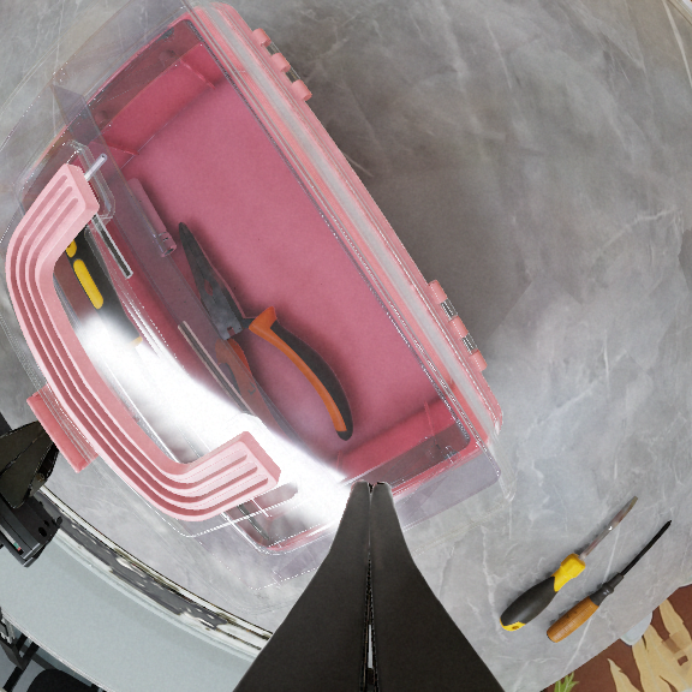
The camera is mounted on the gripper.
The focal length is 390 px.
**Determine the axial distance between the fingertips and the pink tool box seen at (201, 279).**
3.0 cm ahead.

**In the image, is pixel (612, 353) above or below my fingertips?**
In the image, pixel (612, 353) is above the fingertips.

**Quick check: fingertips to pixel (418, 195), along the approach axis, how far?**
Approximately 16.3 cm.

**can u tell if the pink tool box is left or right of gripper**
Hmm, left.

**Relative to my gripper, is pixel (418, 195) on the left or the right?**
I'd say right.

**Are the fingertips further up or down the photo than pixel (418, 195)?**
In the photo, the fingertips appear further down.

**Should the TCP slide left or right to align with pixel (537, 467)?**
Pretty sure it's right.

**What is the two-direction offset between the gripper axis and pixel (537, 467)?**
Go 12.1 cm to the right and 13.0 cm down.

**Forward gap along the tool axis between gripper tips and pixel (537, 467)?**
11.0 cm.

